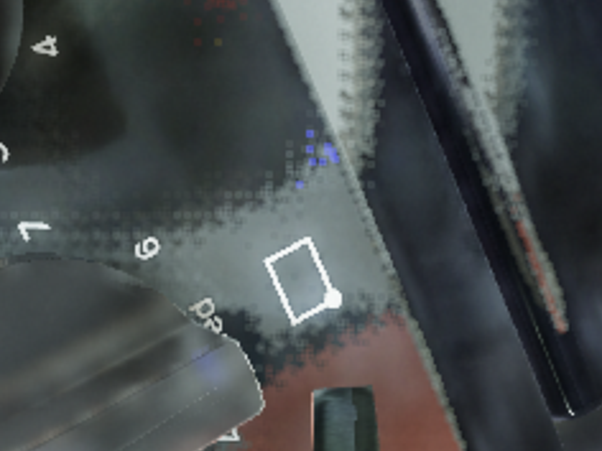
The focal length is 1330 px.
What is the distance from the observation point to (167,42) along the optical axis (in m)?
0.22

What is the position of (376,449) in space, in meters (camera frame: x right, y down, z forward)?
(0.008, 0.024, 0.143)

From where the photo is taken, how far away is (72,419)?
182 millimetres

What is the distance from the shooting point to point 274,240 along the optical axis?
0.23 meters

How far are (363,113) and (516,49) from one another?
7.1 cm

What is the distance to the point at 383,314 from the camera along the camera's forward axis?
24.1 cm

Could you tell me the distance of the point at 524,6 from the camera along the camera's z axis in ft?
1.01

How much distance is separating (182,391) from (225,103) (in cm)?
6.1

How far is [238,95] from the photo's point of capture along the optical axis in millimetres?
229

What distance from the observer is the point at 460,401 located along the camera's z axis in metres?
0.25

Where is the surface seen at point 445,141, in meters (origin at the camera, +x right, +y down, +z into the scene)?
(0.033, -0.019, 0.298)

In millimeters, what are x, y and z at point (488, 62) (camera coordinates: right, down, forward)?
(42, -37, 298)

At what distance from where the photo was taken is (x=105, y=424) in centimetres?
18.0

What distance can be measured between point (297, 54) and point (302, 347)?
2.03 inches

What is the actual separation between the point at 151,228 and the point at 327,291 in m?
0.04

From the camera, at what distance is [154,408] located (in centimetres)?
18.3

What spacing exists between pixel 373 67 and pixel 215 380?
90 mm
